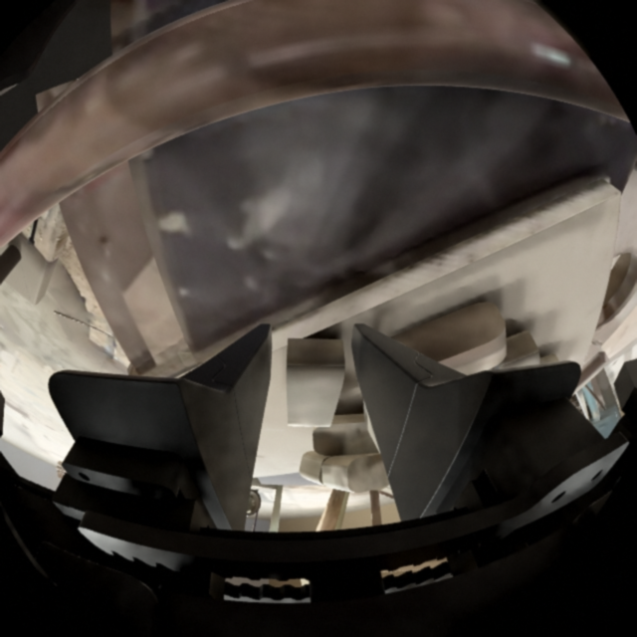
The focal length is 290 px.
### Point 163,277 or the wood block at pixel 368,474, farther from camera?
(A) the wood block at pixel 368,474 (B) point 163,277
A

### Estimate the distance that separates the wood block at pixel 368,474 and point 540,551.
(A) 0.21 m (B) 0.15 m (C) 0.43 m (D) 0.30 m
B

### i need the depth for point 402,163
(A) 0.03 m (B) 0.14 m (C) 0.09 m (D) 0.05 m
C

